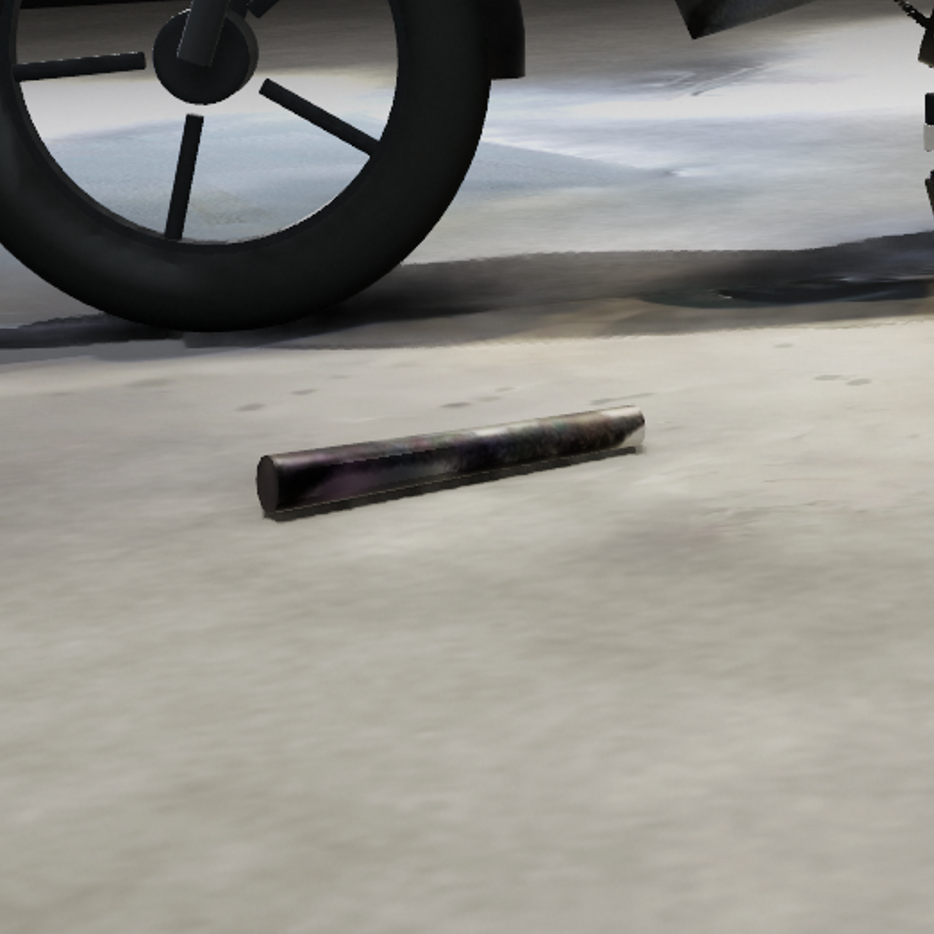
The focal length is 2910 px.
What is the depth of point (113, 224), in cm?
256.9
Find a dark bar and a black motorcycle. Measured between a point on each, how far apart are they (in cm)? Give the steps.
Dark bar: pixel (492, 443), depth ~ 198.4 cm
Black motorcycle: pixel (441, 11), depth ~ 253.9 cm
Difference in the image plane ~ 36.9 cm
Depth difference = 253.9 - 198.4 = 55.5 cm
Distance = sqrt(difference in the image plane**2 + depth difference**2) = sqrt(36.9**2 + 55.5**2) = 66.6 cm
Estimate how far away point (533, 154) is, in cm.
379.6
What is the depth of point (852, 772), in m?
1.337
